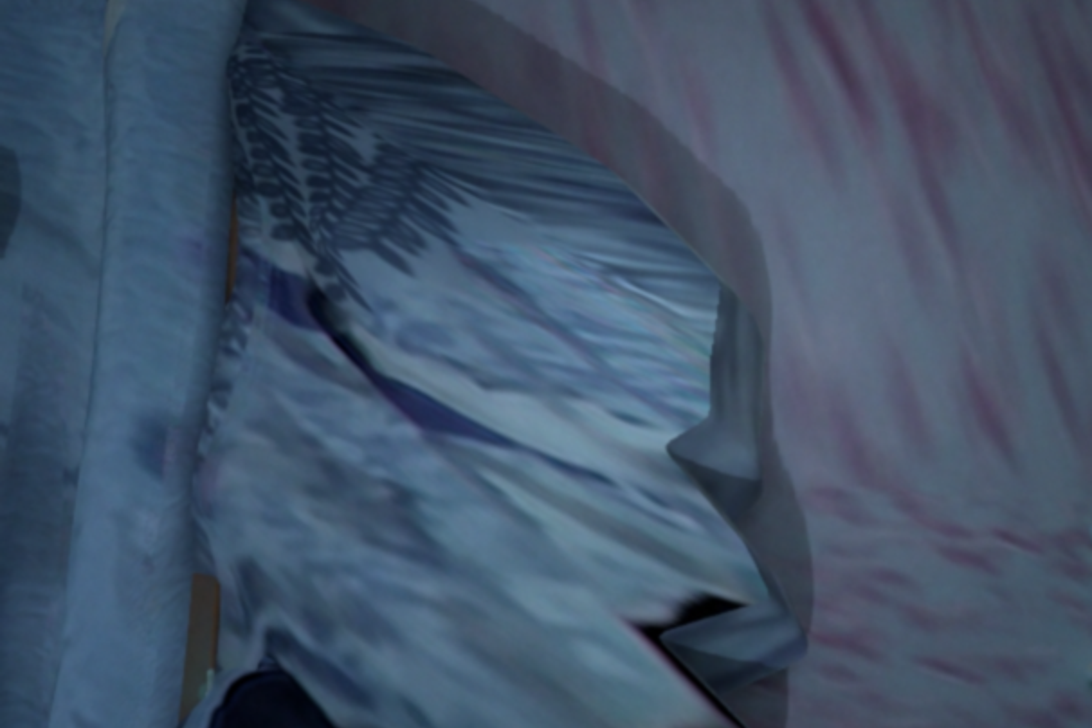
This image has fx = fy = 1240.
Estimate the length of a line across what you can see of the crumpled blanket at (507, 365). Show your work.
True span: about 30.0 cm
Opposite edges: (214, 365), (763, 365)
Span in pixels = 763 - 214 = 549 px
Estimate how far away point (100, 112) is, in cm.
74.1
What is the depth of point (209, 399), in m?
0.613
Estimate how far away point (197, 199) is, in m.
0.627
